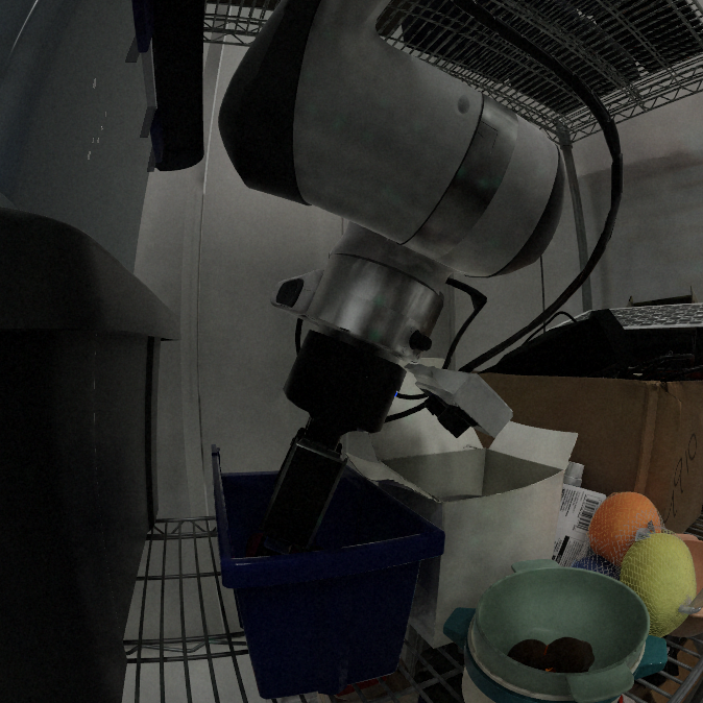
The green pot seen at column 622, row 617 sits 18.7cm from the camera.
Looking through the camera, the checkered calibration board seen at column 680, row 313 is about 47.0cm away.
The camera is separated from the spot at column 452, row 219 by 16.5cm.
The spot at column 397, row 648 has a depth from the camera of 22.1cm.
From the lens, the spot at column 272, row 197 is about 113.8cm away.
